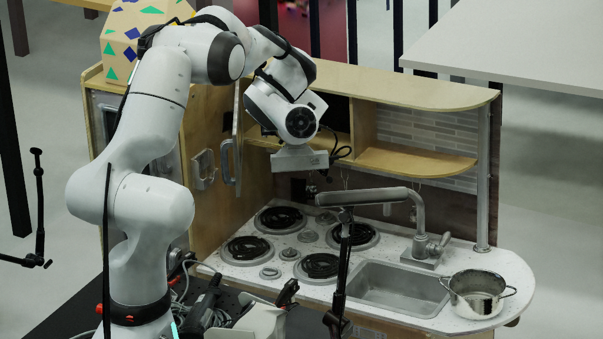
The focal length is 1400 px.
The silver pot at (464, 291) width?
~0.13 m
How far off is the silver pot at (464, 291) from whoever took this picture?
~3.21 m
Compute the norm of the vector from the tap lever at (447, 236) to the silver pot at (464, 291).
~0.17 m
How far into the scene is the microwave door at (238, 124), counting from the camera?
~3.18 m
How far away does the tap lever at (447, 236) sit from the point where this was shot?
~3.34 m
